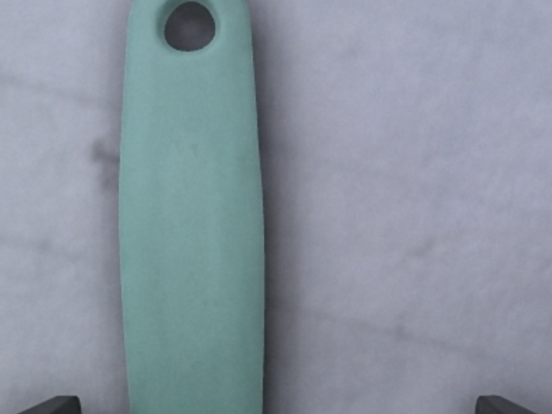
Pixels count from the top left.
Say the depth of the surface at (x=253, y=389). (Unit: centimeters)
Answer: 9.5 cm
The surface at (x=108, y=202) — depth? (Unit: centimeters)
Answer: 10.0 cm
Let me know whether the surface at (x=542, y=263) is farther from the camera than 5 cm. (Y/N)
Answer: Y
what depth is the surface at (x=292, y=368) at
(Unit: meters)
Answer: 0.102 m
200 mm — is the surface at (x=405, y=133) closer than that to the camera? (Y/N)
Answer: Y
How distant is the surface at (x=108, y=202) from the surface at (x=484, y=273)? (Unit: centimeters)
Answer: 5.0 cm
